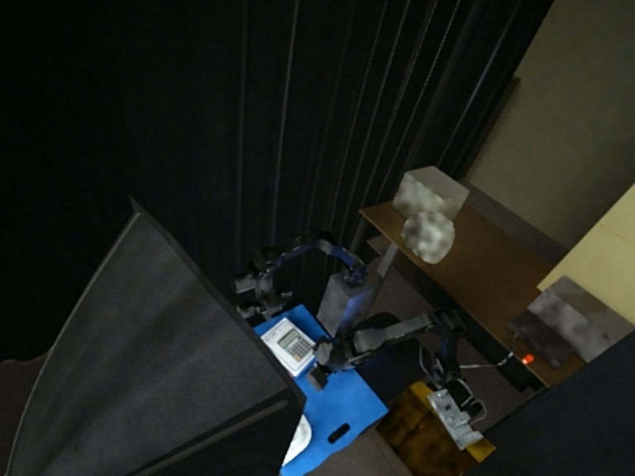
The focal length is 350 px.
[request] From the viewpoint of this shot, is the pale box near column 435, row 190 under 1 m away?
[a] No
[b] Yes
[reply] a
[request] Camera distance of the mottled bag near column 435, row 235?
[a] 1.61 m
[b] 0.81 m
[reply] a
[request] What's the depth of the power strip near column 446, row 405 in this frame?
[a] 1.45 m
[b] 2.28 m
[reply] a
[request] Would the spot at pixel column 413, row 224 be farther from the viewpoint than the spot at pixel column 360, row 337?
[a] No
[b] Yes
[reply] b
